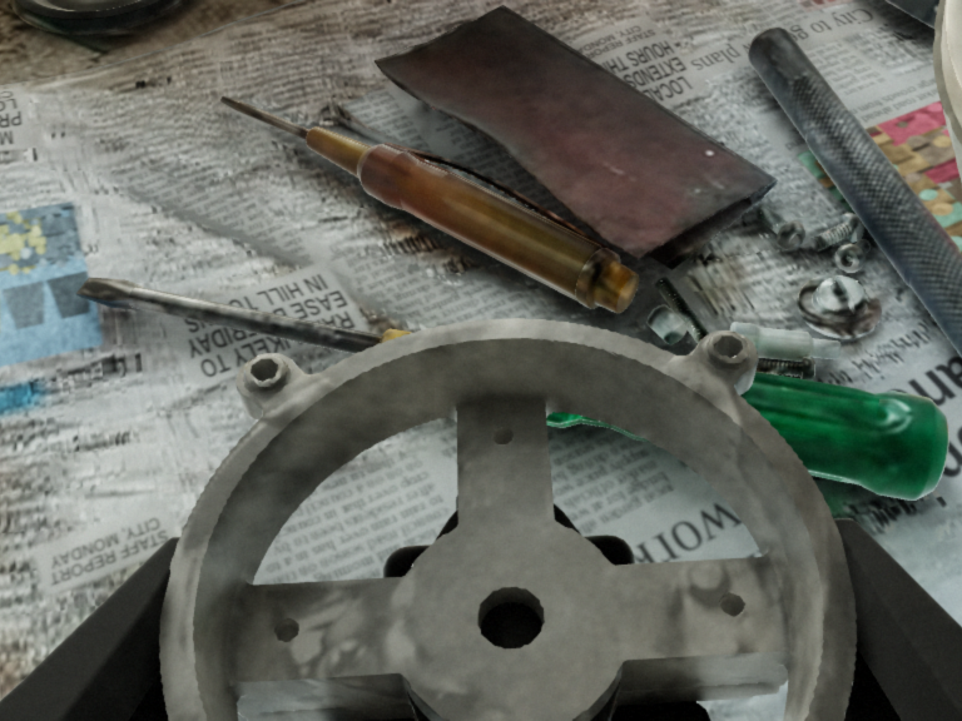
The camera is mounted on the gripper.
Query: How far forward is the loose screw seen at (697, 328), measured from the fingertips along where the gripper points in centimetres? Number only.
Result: 8.8
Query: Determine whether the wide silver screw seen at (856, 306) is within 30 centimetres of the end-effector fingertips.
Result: Yes.
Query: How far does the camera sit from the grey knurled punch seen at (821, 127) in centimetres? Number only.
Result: 25.4
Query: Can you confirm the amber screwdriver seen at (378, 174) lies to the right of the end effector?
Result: No.
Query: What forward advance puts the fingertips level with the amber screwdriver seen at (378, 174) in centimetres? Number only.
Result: 12.9
